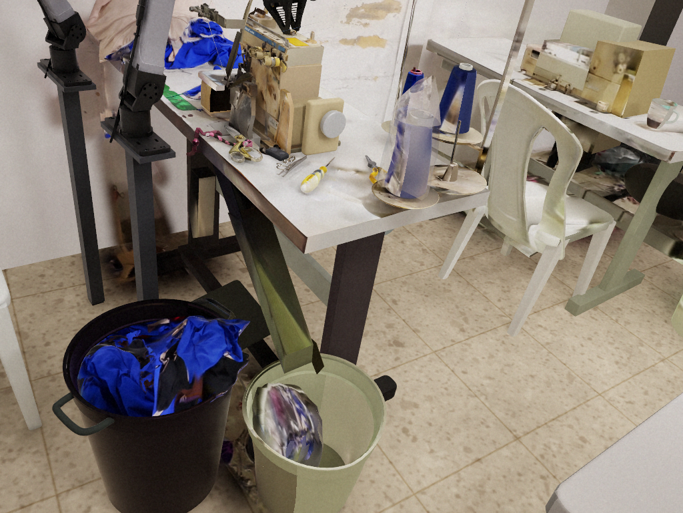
is the dark round tub at pixel (173,455) further away than 3 meters from cam
Write 1 for yes and 0 for no. -> 0
What distance separates the sewing machine handwheel at pixel (329,125) from the camera? -> 1.26 meters
Compute the depth of the thread stand at pixel (465,184) in camera coordinates. -> 1.19 meters
how far is the thread stand at pixel (465,184) from the sewing machine handwheel at pixel (329,125) in real life -> 0.33 meters
Please tell me the depth of the blue thread cone at pixel (422,130) as seen from the camera. -> 1.01 meters
which is nearer, point (187,17) or point (139,392) -> point (139,392)
At what distance from the camera does point (353,369) appear? -> 1.45 meters
